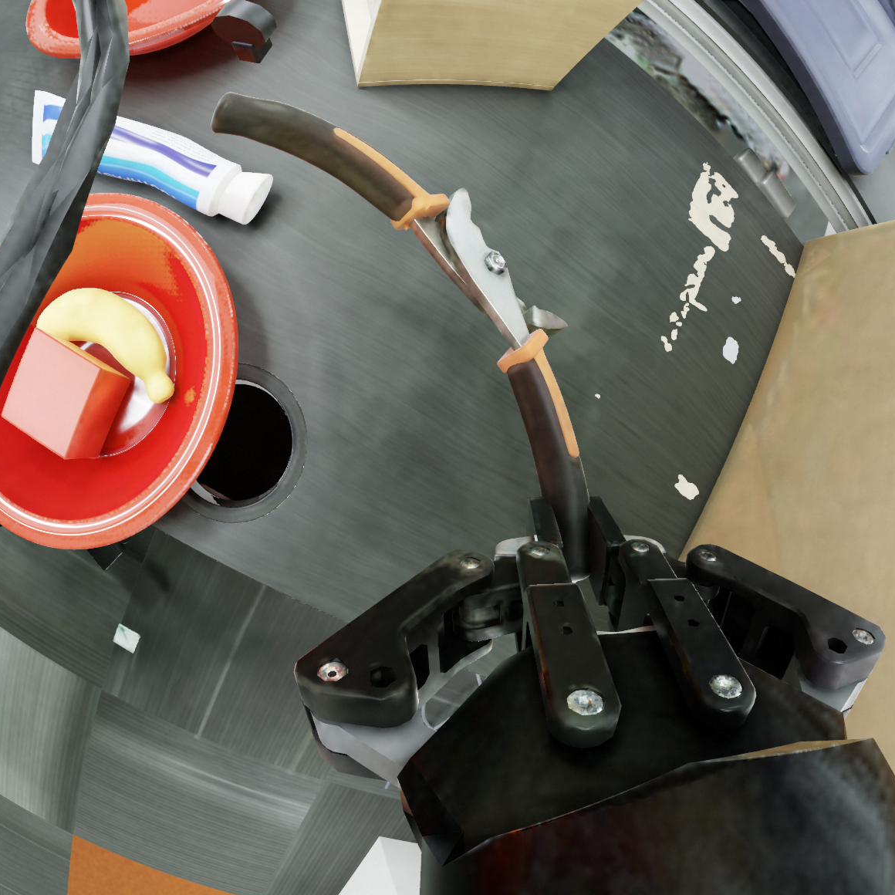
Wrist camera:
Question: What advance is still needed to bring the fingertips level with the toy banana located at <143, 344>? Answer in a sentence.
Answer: Moving straight along its axis, the tool tip reaches the level of the toy banana located at <143, 344> after 5.8 cm.

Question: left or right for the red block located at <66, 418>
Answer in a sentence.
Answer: To grasp the red block located at <66, 418>, the jaws have to slide left.

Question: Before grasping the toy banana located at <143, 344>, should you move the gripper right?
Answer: no

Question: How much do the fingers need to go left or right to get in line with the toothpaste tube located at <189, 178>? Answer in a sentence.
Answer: Lining my fingers up with the toothpaste tube located at <189, 178> takes a sideways move of 17.7 cm to the left.

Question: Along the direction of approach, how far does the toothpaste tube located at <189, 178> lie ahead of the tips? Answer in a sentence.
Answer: The forward offset of the toothpaste tube located at <189, 178> from the gripper's fingertips along the tool axis is 7.5 cm.

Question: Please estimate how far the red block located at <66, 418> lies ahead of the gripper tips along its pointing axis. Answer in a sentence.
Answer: The remaining forward travel before the fingers are even with the red block located at <66, 418> is 1.5 cm.

